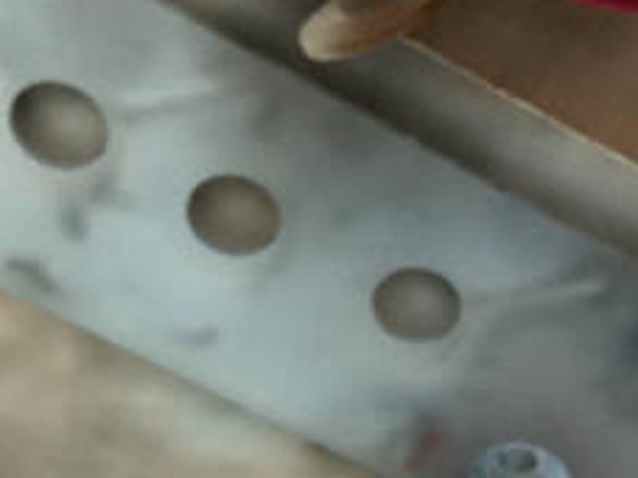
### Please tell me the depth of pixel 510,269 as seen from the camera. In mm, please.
Roughly 158 mm from the viewpoint.

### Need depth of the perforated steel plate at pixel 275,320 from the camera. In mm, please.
Around 165 mm.

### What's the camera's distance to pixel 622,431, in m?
The depth is 0.168 m.

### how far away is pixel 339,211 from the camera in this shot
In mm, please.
I'd say 157 mm.

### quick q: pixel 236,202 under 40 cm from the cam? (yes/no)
Yes.

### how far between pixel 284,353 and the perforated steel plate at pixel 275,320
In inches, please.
Estimated: 0.2 in.

